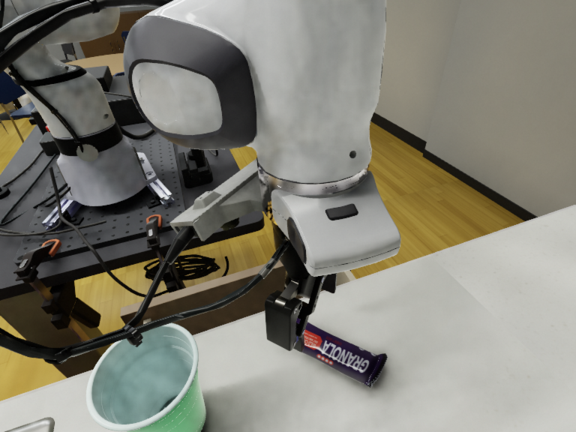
Operator: Which is nearer to us in this shot, the snack bar at (x=352, y=367) or the spot at pixel (x=121, y=121)?
Robot: snack bar at (x=352, y=367)
Operator: Distance of the spot at pixel (x=460, y=420) from the lens? Report lengths in cm.
Robot: 32.9
Operator: The spot at pixel (x=10, y=10) vs the spot at pixel (x=325, y=361): how much deeper into the scene is the first? Report lengths in cm.
Robot: 5.9
Operator: Work out how far the spot at pixel (x=138, y=43) is from the camera's viewpoint. Report lengths in cm.
Robot: 18.7
Operator: How far is the spot at pixel (x=322, y=193) from me, looking through this camera? Report lengths in cm.
Robot: 21.3
Operator: Q: distance between the spot at pixel (x=138, y=43) and the snack bar at (x=352, y=367)? Report lengths in cm.
Robot: 37.1
Operator: What distance is the spot at pixel (x=511, y=336) from the camera at? Report lengths in cm.
Robot: 40.0
Operator: Give the 3D distance separating the spot at pixel (x=511, y=336) and the spot at pixel (x=325, y=361). Report lengths in cm.
Robot: 24.7
